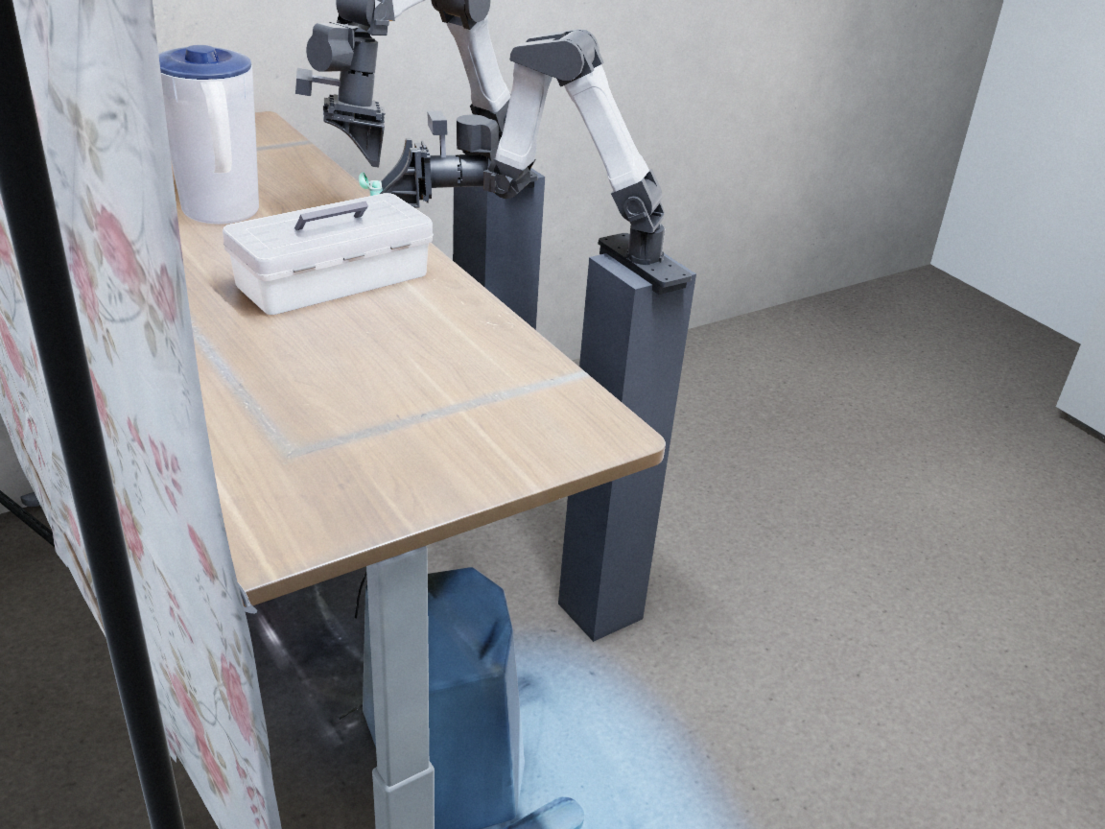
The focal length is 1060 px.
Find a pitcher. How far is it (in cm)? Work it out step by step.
Location: (230, 164)
Endpoints: (207, 79), (221, 223)
Size in the image = √((221 − 207)² + (223 − 79)²) = 145 px
True size ≈ 25.4 cm
Depth = focal length × true size ÷ size in the image = 1060 × 25.4 ÷ 145 = 185.7 cm
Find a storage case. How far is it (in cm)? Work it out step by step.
Location: (322, 247)
Endpoints: (233, 273), (432, 233)
Size in the image = √((432 − 233)² + (273 − 233)²) = 203 px
True size ≈ 32.1 cm
Depth = focal length × true size ÷ size in the image = 1060 × 32.1 ÷ 203 = 167.6 cm
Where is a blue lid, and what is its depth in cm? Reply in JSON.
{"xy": [232, 64], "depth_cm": 176.5}
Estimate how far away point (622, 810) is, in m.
2.009
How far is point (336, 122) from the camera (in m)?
1.802
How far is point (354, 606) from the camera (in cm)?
237.5
